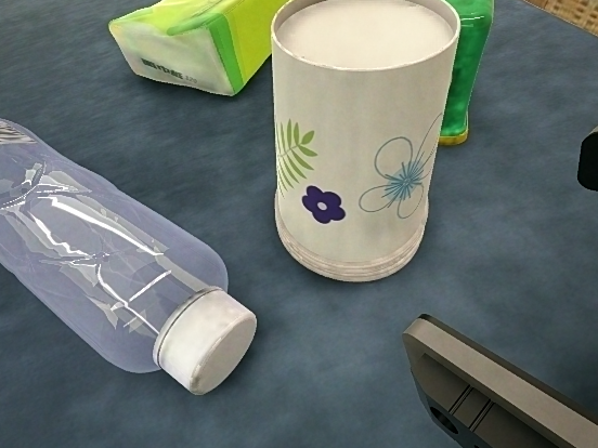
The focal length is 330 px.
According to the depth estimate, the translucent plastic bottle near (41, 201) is 13.0 cm from the camera.
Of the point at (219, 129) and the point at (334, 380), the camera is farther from the point at (219, 129).
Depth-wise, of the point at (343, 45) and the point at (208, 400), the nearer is the point at (343, 45).
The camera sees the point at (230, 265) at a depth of 16.9 cm.
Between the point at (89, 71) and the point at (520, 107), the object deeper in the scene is the point at (89, 71).
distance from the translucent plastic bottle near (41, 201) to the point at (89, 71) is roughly 20.9 cm
